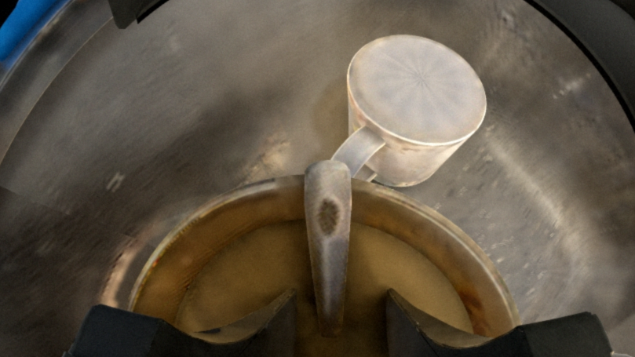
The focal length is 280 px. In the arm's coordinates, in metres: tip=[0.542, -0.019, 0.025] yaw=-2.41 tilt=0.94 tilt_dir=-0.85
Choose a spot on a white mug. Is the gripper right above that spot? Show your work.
White mug: at (403, 143)
Going straight down, the gripper lands at: (341, 282)
Offset right in the image ≈ 0.029 m
Offset up in the image ≈ 0.070 m
Image right, in the arm's axes = (cos(yaw), sin(yaw)) = (cos(-2.41), sin(-2.41)) = (-0.744, -0.668)
Image up, in the arm's axes = (-sin(yaw), cos(yaw)) = (0.668, -0.744)
Move = offset right × image right + offset up × image up = 0.029 × (-0.744, -0.668) + 0.070 × (0.668, -0.744) = (0.025, -0.071) m
Goal = tip + move = (0.542, -0.019) + (0.025, -0.071) = (0.567, -0.090) m
Distance to move = √(0.025² + (-0.071)²) = 0.075 m
Lined up (within 0.02 m)? 0.075 ≥ 0.02, so no
